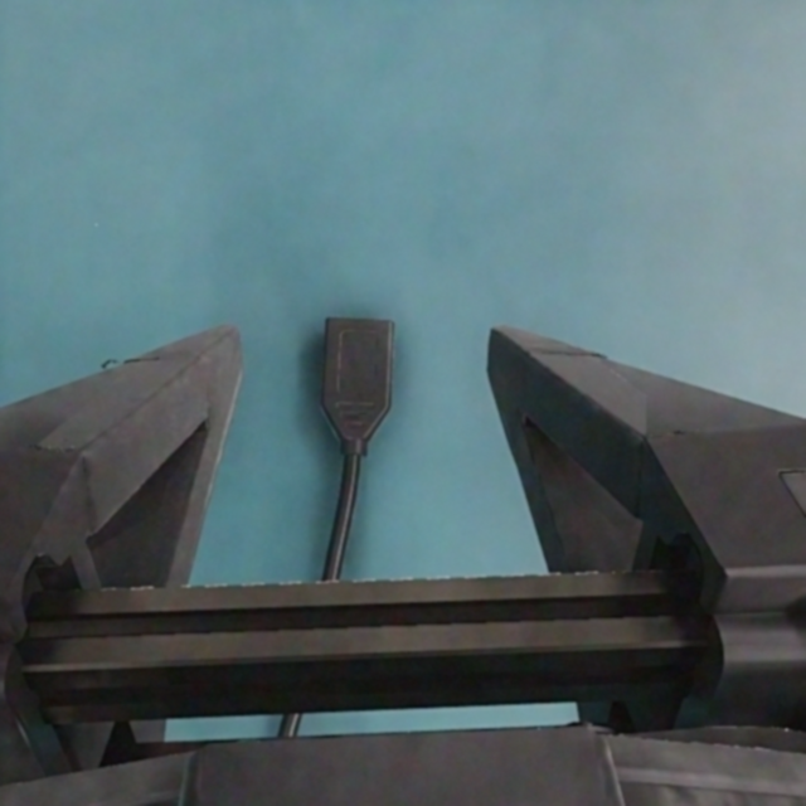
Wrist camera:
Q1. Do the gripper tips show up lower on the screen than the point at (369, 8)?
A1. Yes

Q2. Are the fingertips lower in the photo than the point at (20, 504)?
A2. No

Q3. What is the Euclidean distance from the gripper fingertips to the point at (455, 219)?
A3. 7.0 centimeters

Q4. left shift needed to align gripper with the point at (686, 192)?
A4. No

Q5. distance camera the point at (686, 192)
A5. 22.3 centimeters

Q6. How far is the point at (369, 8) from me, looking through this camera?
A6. 23.0 centimeters

